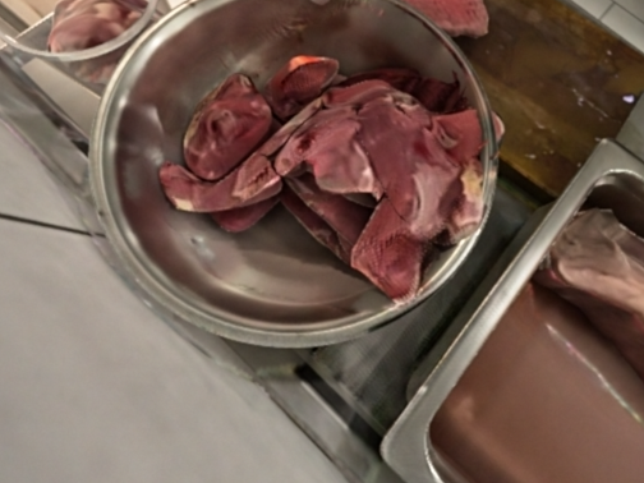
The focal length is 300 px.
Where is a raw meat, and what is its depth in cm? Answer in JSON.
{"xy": [400, 248], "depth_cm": 23.4}
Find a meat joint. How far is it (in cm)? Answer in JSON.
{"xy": [634, 308], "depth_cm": 23.2}
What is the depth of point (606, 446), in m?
0.260
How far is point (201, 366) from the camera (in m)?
0.212
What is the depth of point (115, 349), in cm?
16.1
